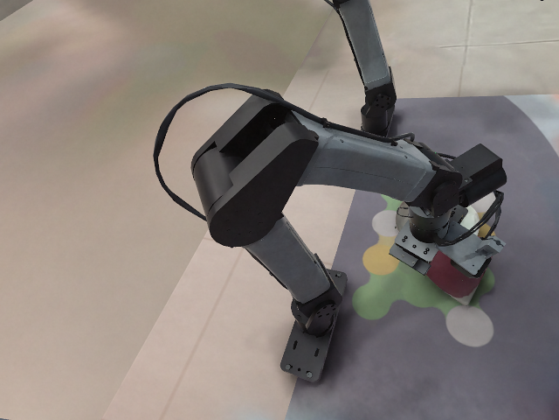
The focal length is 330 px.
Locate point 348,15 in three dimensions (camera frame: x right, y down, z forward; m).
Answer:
(0.131, -0.371, 0.639)

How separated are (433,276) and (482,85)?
0.60 m

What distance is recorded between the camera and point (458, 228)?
0.52 meters

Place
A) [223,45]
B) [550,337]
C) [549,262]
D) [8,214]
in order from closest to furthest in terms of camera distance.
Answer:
[550,337] < [549,262] < [8,214] < [223,45]

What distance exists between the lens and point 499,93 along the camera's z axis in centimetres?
86.2

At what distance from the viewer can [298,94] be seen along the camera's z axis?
1098 millimetres

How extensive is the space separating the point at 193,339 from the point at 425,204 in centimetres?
50.9

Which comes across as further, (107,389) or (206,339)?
(107,389)

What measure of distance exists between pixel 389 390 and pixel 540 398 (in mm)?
202

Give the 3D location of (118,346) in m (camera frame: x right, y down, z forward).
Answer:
(-0.404, 0.341, 0.839)

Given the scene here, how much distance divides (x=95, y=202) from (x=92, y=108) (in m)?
0.76

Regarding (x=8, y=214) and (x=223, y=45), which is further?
(x=223, y=45)

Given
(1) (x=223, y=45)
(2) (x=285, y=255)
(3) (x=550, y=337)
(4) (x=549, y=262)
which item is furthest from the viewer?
(1) (x=223, y=45)

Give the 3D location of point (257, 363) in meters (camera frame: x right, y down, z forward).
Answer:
(-0.040, 0.277, 0.605)

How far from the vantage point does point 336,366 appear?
0.57m

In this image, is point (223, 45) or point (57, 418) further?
point (223, 45)

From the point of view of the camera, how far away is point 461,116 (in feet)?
2.77

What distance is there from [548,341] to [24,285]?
1.34 metres

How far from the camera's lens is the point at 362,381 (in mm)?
543

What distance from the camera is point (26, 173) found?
149.6cm

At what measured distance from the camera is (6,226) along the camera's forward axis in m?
1.29

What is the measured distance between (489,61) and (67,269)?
1405 millimetres

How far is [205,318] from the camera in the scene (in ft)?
2.25
